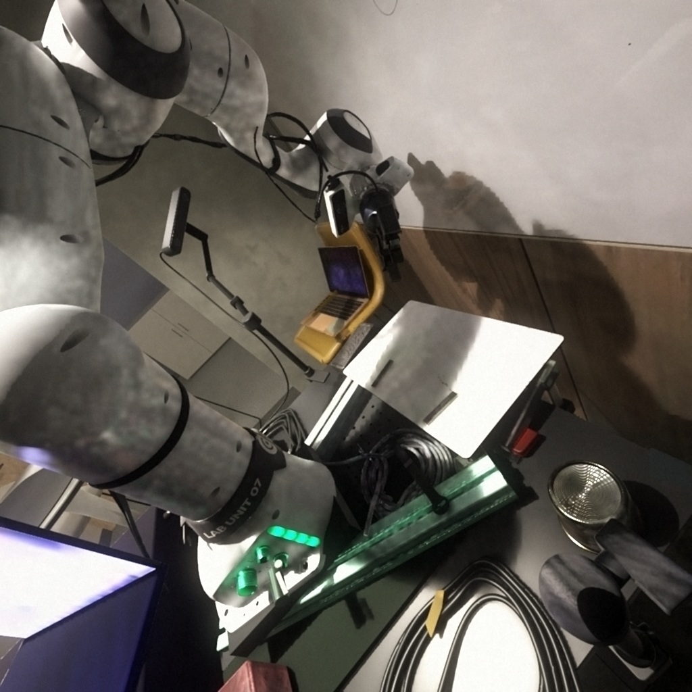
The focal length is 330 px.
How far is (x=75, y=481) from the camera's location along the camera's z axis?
0.990 m

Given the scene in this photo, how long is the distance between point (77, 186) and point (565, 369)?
1233mm

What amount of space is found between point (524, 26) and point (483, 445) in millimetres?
557

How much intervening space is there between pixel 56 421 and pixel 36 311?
69mm

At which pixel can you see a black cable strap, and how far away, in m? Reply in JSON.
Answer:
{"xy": [426, 486], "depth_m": 0.391}

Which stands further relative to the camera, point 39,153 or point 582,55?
point 582,55

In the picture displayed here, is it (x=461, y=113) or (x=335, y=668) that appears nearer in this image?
(x=335, y=668)

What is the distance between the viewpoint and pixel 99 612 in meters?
0.478

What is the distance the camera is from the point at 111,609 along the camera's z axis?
46.4 centimetres

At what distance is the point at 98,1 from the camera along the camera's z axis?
264 millimetres

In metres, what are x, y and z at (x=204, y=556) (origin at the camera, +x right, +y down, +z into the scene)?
(-0.169, 0.251, 0.388)

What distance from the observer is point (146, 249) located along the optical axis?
4.066ft

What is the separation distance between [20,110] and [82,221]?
0.276 feet

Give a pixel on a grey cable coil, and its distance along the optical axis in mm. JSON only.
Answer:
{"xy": [376, 495], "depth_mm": 424}

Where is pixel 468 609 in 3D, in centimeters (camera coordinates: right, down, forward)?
(12.5, 26.9, 33.2)

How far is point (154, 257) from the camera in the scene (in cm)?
125.9

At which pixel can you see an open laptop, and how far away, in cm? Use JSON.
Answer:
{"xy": [343, 267], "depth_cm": 131.2}

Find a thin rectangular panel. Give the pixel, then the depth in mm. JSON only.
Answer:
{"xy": [465, 357], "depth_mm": 475}

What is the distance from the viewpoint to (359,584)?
402 mm

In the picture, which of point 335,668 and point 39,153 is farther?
point 335,668

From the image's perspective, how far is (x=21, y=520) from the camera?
1060mm
